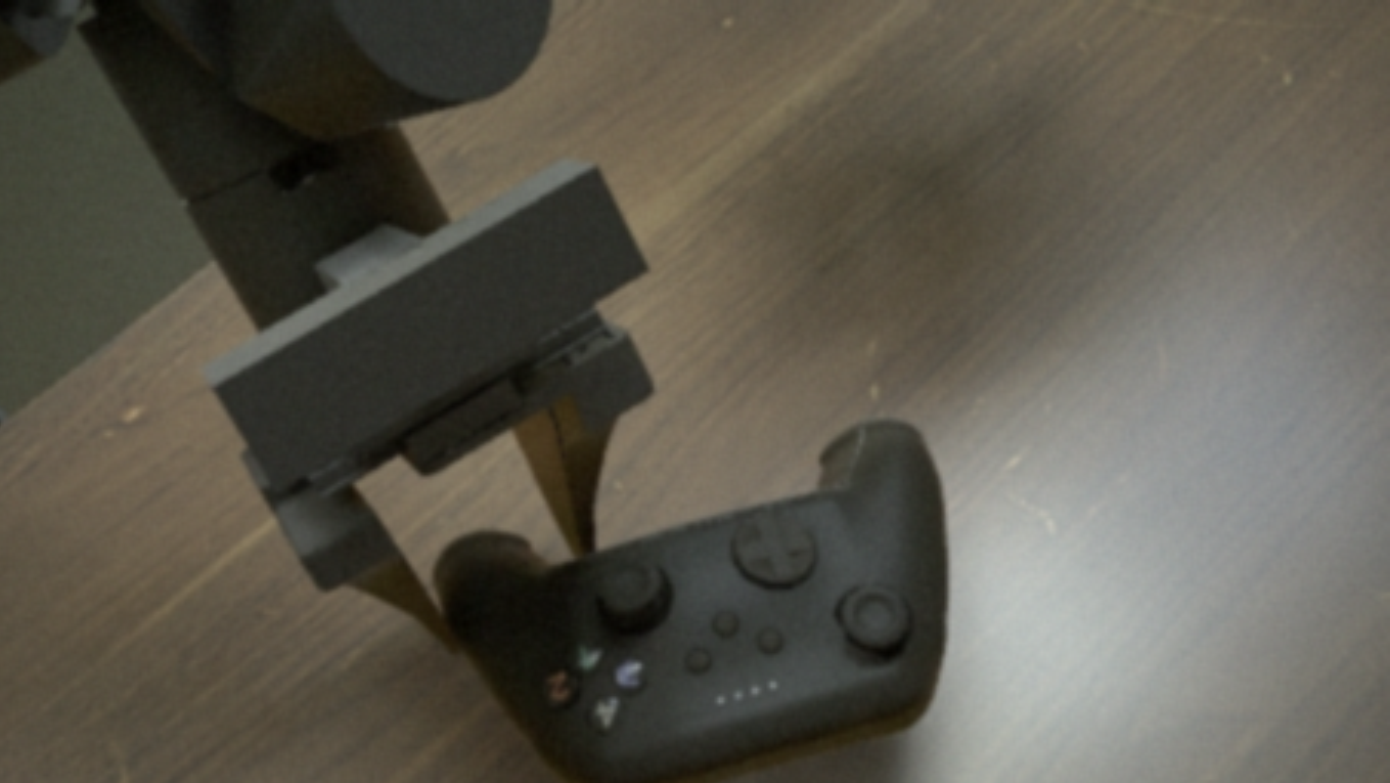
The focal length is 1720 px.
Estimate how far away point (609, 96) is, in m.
0.67
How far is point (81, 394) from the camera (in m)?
0.65
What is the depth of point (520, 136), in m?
0.67
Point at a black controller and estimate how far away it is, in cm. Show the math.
Location: (823, 591)
Edges: (485, 690), (948, 556)
Size in the image = √((948 - 485)² + (690 - 556)²) = 482 px
Actual size ≈ 13.8 cm
Depth = focal length × actual size / size in the image = 1720 × 13.8 / 482 = 49.2 cm
